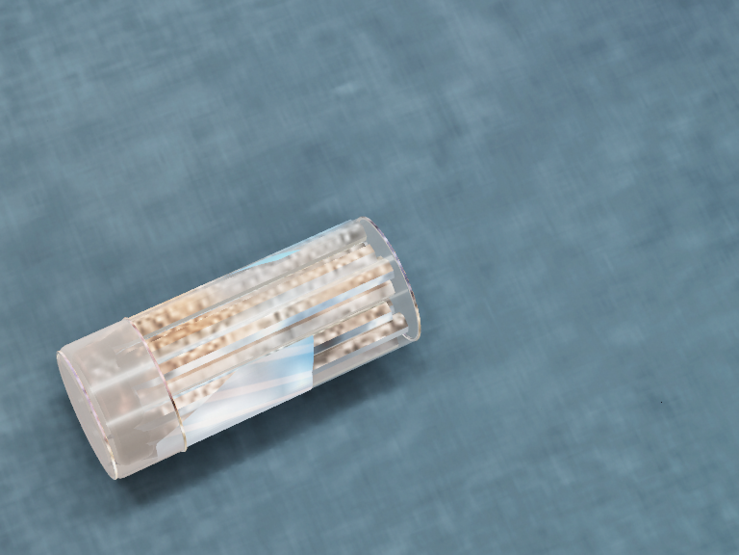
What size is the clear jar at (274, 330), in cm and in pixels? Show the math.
Actual size ~ 9.0 cm
Opposite edges: (162, 380), (405, 272)
Size in pixels = sqrt((405 - 162)**2 + (380 - 272)**2) = 266 px
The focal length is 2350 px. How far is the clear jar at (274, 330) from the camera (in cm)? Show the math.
Distance = focal length * actual size / size in pixels = 2350 * 9.0 / 266 = 79.5 cm
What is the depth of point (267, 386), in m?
0.79
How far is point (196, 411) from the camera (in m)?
0.78
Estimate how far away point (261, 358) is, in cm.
78.1
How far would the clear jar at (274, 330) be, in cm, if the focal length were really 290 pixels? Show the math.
Distance = focal length * actual size / size in pixels = 290 * 9.0 / 266 = 9.8 cm
